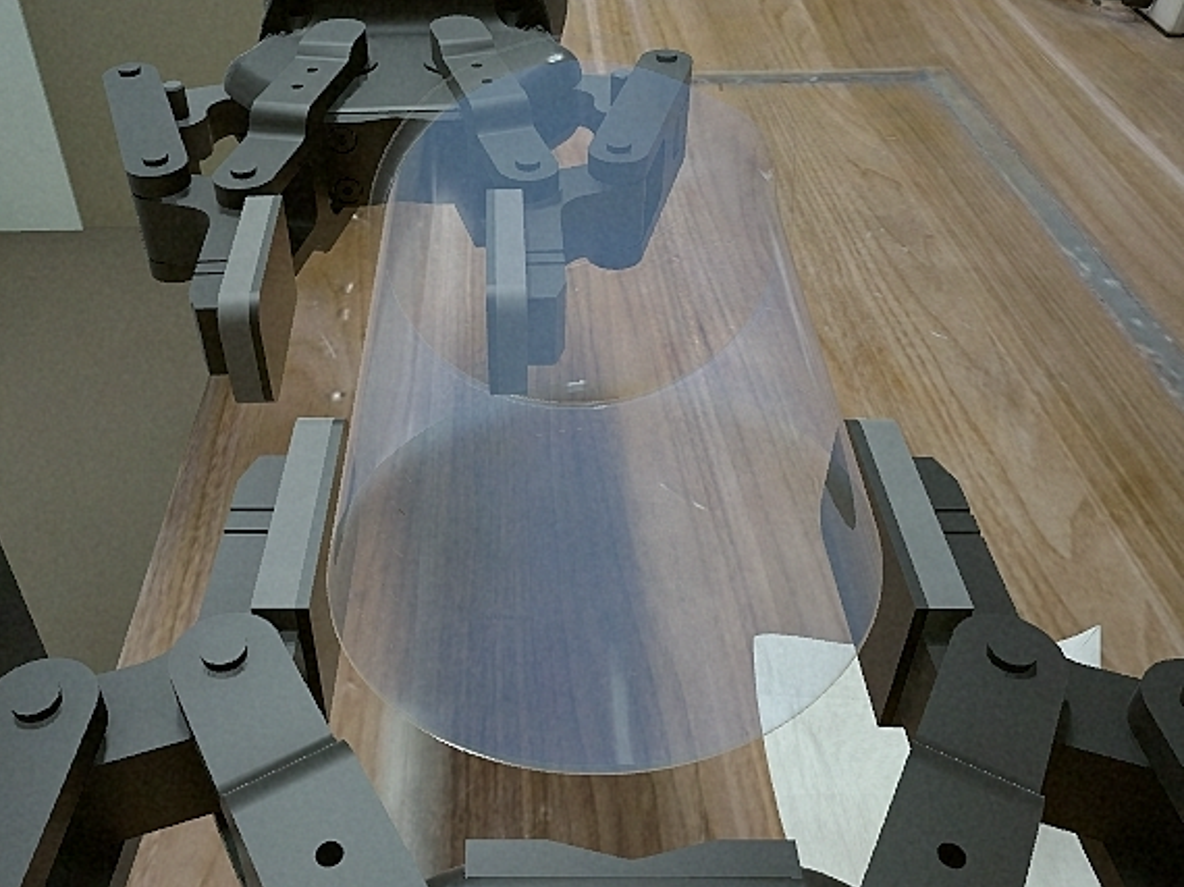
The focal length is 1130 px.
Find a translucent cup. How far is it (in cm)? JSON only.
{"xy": [665, 568], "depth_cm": 13.4}
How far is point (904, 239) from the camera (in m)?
0.64
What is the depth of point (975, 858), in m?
0.10
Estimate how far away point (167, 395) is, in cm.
193.9
